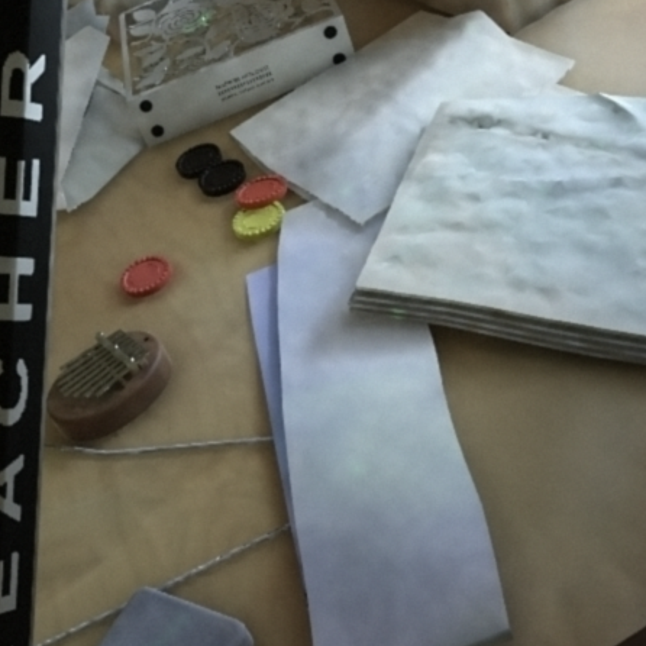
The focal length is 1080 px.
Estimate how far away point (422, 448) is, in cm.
45.5
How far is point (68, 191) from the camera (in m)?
0.733
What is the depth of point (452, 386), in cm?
50.3
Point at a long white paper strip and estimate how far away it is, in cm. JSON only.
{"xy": [399, 609], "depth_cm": 40.9}
